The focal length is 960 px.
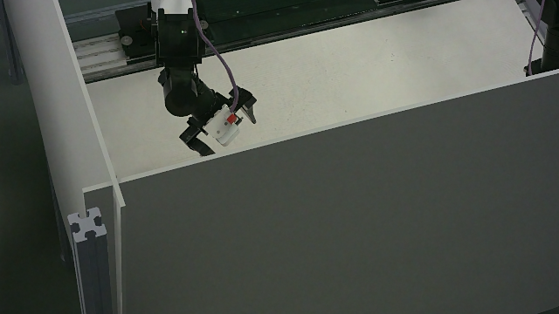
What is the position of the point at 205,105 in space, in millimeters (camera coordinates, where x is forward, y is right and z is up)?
(1714, -131, 91)

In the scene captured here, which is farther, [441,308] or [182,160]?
[182,160]

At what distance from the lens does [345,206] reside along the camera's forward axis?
3.879 feet

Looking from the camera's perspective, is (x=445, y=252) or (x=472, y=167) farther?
(x=445, y=252)

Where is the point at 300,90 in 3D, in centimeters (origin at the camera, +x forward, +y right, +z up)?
(214.3, 4.8, 14.9)

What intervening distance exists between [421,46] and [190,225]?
1.30 m

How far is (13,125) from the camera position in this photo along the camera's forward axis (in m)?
2.88

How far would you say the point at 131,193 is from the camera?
3.152 ft

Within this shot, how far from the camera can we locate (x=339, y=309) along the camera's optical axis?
1.53m

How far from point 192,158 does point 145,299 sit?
2.745 feet

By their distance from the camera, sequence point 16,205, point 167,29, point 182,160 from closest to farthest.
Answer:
point 167,29
point 182,160
point 16,205

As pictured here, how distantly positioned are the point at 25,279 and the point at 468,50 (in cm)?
133.8

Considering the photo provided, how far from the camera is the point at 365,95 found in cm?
215.7

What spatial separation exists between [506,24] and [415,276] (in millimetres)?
991

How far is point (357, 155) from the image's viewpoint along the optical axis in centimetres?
107.3

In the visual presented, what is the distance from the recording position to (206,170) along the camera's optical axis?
0.98 meters

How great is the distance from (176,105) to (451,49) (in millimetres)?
864

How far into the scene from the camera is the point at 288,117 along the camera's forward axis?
2102mm

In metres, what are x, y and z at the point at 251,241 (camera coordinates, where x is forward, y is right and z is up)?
(1.169, -0.034, -0.102)

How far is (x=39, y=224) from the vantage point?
2728 mm

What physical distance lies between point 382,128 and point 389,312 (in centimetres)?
68.9

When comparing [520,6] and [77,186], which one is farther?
[520,6]

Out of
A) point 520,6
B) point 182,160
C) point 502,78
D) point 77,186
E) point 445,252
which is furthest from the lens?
point 520,6
